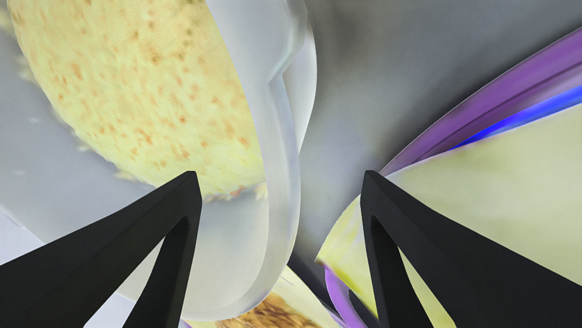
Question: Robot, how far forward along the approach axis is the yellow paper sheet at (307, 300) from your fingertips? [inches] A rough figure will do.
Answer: 4 in

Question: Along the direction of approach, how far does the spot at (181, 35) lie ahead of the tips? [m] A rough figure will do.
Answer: 0.07 m

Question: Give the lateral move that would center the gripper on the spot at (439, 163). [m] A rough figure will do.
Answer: right by 0.08 m

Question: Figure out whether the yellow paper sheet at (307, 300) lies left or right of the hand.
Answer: right

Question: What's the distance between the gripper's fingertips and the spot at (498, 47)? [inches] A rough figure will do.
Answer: 5 in

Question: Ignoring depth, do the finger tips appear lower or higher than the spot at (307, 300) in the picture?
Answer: higher

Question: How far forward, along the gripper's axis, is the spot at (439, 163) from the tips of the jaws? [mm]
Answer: 56 mm

